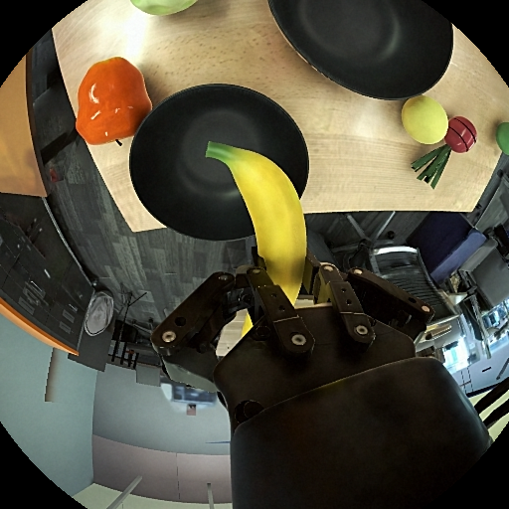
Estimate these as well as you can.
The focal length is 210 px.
> What's nearer the fingertips, the red radish @ (463, 142) or the pale yellow ball @ (418, 118)? Reply in plain English.
The hand is nearer to either the red radish @ (463, 142) or the pale yellow ball @ (418, 118), and that one is the pale yellow ball.
> The orange-red bell pepper @ (117, 82): lateral and vertical shift needed to align the TCP? Reply in plain English.
Lining up the fingers on the orange-red bell pepper @ (117, 82) means moving them 0.128 m left and 0.156 m up.
> How much more forward travel do the fingers need to be level with the orange-red bell pepper @ (117, 82)? Reply in plain English.
The orange-red bell pepper @ (117, 82) lies ahead of the gripper tips, along the gripper axis, by 0.014 m.
